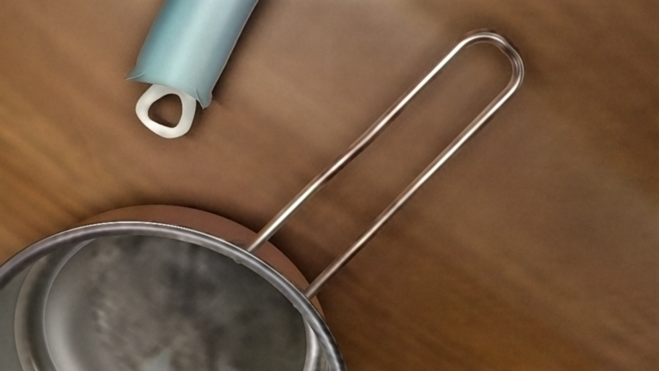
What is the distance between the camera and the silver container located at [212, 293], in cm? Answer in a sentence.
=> The silver container located at [212, 293] appears at a camera distance of 17.6 cm.
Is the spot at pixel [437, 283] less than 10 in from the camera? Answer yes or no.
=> Yes.
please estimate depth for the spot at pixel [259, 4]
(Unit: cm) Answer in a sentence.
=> The depth of the spot at pixel [259, 4] is 14.8 cm.
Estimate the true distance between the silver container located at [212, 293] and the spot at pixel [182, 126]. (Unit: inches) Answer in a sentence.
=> distance from the silver container located at [212, 293] to the spot at pixel [182, 126] is roughly 1.9 in
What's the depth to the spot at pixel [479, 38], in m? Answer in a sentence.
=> The z-distance from the camera to the spot at pixel [479, 38] is 0.124 m.
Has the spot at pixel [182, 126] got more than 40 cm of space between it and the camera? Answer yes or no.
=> No.
